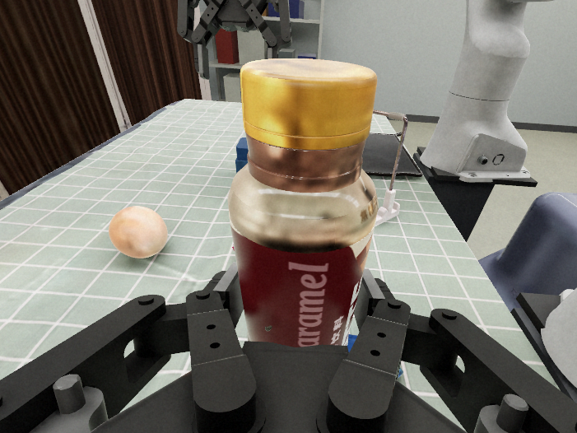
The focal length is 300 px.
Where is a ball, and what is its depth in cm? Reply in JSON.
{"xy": [141, 225], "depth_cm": 33.3}
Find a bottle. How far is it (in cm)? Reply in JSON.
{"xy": [319, 227], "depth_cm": 8.8}
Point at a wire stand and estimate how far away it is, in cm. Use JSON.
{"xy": [382, 216], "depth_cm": 45.1}
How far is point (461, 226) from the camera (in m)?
0.690
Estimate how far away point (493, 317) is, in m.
0.323
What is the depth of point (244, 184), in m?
0.096
